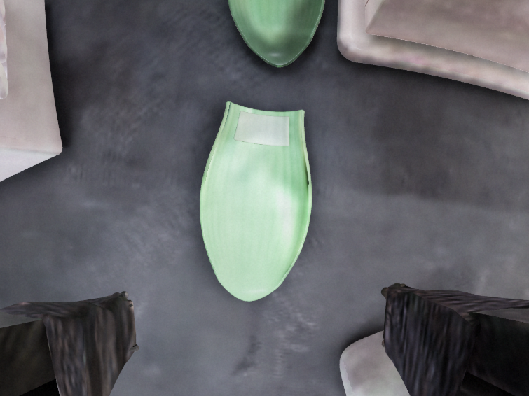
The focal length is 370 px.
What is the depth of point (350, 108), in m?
0.117
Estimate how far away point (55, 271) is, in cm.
13.2
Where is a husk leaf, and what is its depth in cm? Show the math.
Pixel: (246, 211)
Edge pixels: (244, 300), (266, 110)
Span in pixels = sqrt((266 - 244)^2 + (300 - 110)^2) = 191 px
Physical span ≈ 6.5 cm
Distance from the camera = focal length * physical span / span in pixels = 370 * 6.5 / 191 = 12.6 cm
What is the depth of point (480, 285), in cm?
12.7
